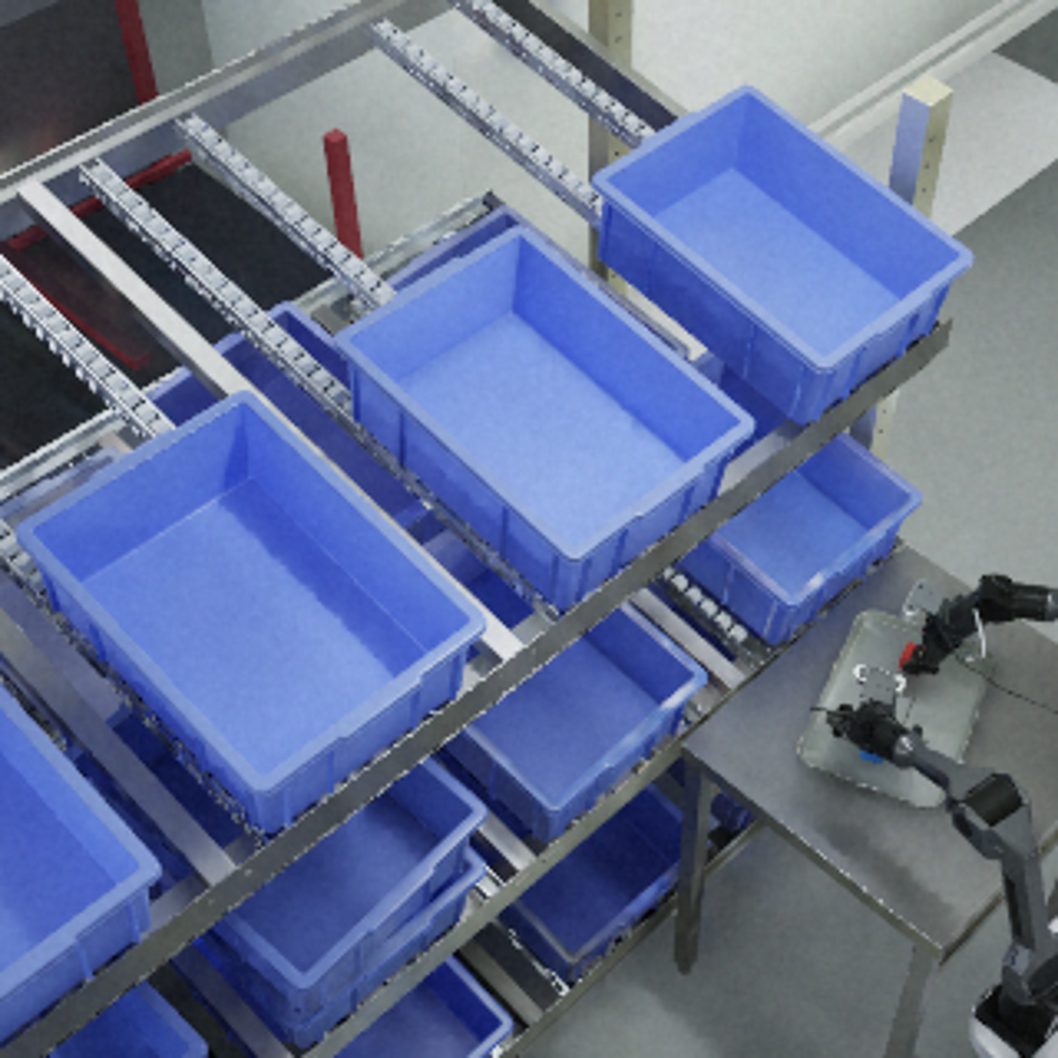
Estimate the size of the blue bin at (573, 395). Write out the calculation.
Real size: about 50.5 cm
Opposite edges: (410, 285), (670, 528)
Size in the image = sqrt((670 - 410)^2 + (528 - 285)^2) = 356 px
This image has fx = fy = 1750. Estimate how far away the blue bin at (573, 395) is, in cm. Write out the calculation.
Distance = focal length * real size / size in the image = 1750 * 50.5 / 356 = 248.2 cm
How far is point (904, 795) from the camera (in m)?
2.84
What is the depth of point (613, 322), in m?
2.52
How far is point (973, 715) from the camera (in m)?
2.93
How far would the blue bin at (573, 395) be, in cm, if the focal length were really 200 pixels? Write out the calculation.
Distance = focal length * real size / size in the image = 200 * 50.5 / 356 = 28.4 cm
